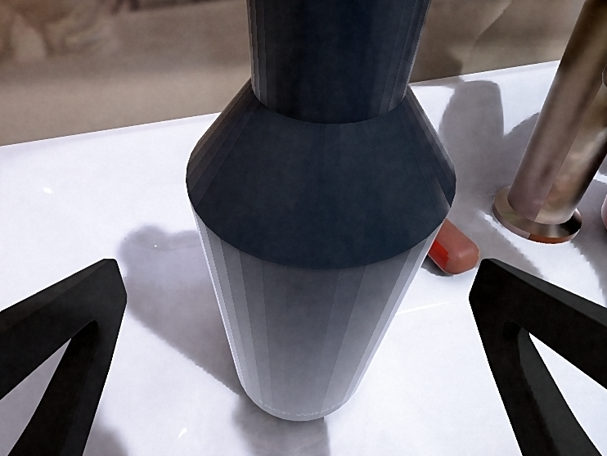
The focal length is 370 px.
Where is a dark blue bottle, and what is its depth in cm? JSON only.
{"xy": [369, 208], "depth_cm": 6.4}
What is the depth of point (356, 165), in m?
0.062
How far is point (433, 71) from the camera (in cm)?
23.1
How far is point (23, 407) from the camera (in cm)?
15.0
